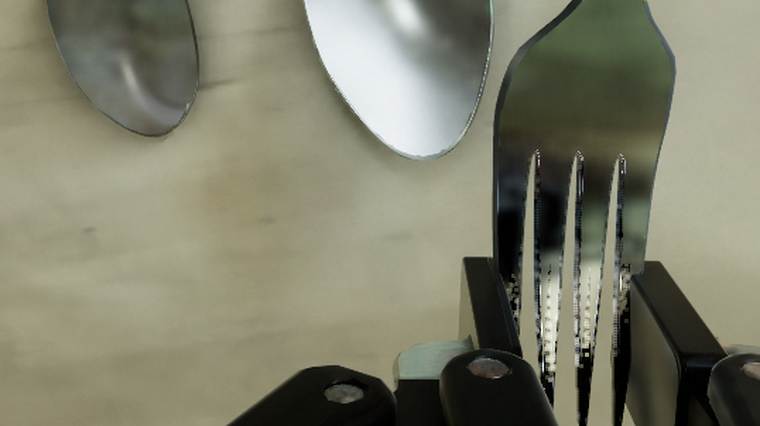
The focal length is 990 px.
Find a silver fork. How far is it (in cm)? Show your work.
Location: (555, 117)
Edges: (493, 172), (652, 197)
Apparent size = sqrt((652 - 493)^2 + (197 - 172)^2) = 161 px
Real size ≈ 2.6 cm
Depth = focal length * real size / apparent size = 990 * 2.6 / 161 = 16.0 cm
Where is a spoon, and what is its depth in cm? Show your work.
Location: (432, 4)
Edges: (318, 55), (491, 55)
Apparent size = 491 - 318 = 173 px
Real size ≈ 3.9 cm
Depth = focal length * real size / apparent size = 990 * 3.9 / 173 = 22.3 cm
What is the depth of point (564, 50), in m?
0.147
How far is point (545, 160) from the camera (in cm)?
15.6
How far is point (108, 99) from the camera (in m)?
0.241
